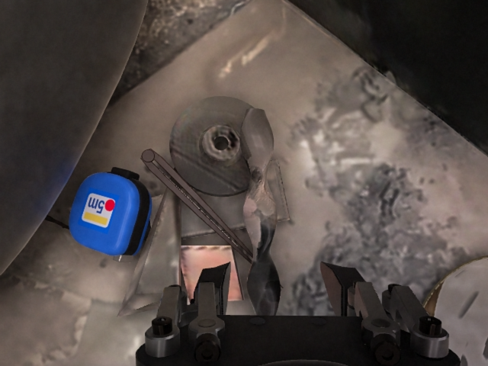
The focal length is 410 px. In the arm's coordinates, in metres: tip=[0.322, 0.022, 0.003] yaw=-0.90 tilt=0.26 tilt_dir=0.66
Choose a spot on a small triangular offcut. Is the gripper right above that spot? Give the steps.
Small triangular offcut: at (158, 252)
Going straight down, the gripper lands at: (270, 260)
Offset right in the picture ≈ -0.086 m
Offset up in the picture ≈ 0.006 m
Picture right, in the arm's axes = (cos(yaw), sin(yaw)) = (cos(-0.90), sin(-0.90)) = (0.622, -0.783)
Picture up, in the arm's axes = (-sin(yaw), cos(yaw)) = (0.783, 0.622)
Move = offset right × picture right + offset up × picture up = -0.086 × (0.622, -0.783) + 0.006 × (0.783, 0.622) = (-0.049, 0.071) m
New position = tip + move = (0.322, 0.022) + (-0.049, 0.071) = (0.273, 0.093) m
Length of the move = √((-0.049)² + 0.071²) = 0.086 m
Lined up (within 0.02 m)? 0.086 ≥ 0.02, so no
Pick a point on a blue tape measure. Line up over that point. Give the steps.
Blue tape measure: at (112, 225)
Going straight down, the gripper lands at: (270, 260)
Offset right in the picture ≈ -0.118 m
Offset up in the picture ≈ 0.027 m
Picture right, in the arm's axes = (cos(yaw), sin(yaw)) = (cos(-0.90), sin(-0.90)) = (0.622, -0.783)
Picture up, in the arm's axes = (-sin(yaw), cos(yaw)) = (0.783, 0.622)
Move = offset right × picture right + offset up × picture up = -0.118 × (0.622, -0.783) + 0.027 × (0.783, 0.622) = (-0.052, 0.109) m
New position = tip + move = (0.322, 0.022) + (-0.052, 0.109) = (0.270, 0.131) m
Length of the move = √((-0.052)² + 0.109²) = 0.121 m
Lined up to begin with (within 0.02 m)? 0.121 ≥ 0.02, so no
